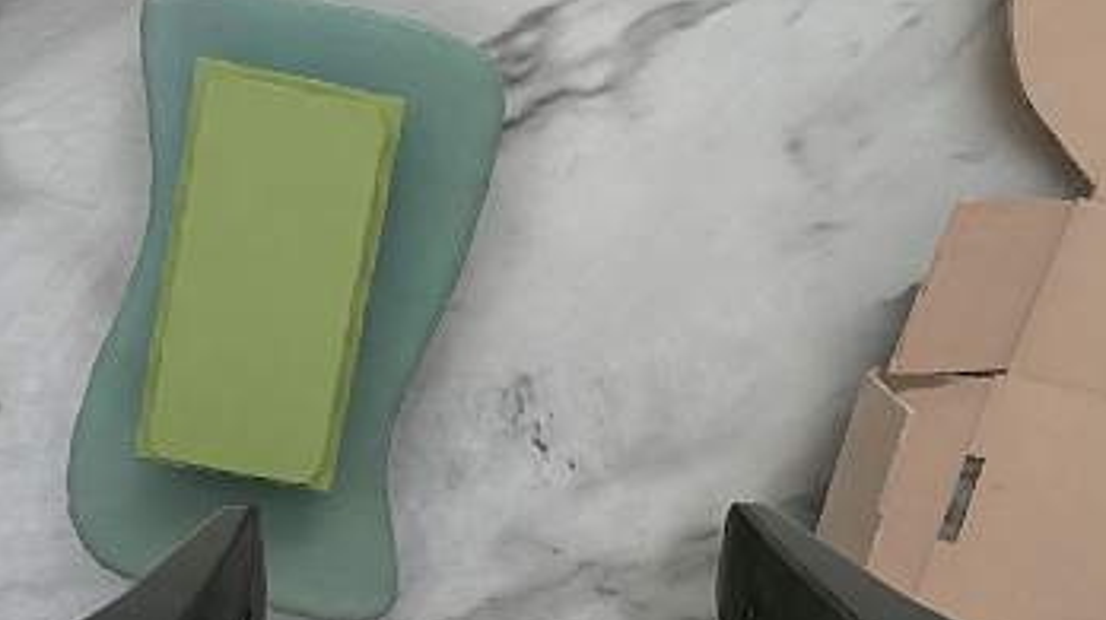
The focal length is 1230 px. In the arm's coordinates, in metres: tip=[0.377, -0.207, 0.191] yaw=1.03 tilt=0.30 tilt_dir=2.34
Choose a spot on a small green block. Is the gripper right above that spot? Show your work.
Small green block: pixel (268, 332)
Where the gripper would land: (421, 362)
Gap right in the image ≈ -0.028 m
Gap up in the image ≈ 0.017 m
Image right, in the arm's axes = (cos(yaw), sin(yaw)) = (cos(1.03), sin(1.03)) = (0.515, 0.857)
Image up, in the arm's axes = (-sin(yaw), cos(yaw)) = (-0.857, 0.515)
Move = gap right * image right + gap up * image up = -0.028 * (0.515, 0.857) + 0.017 * (-0.857, 0.515) = (-0.029, -0.015) m
Target = tip + move = (0.377, -0.207) + (-0.029, -0.015) = (0.348, -0.222) m
Length of the move = sqrt((-0.029)^2 + (-0.015)^2) = 0.033 m
Lined up (within 0.02 m)? 0.033 >= 0.02, so no
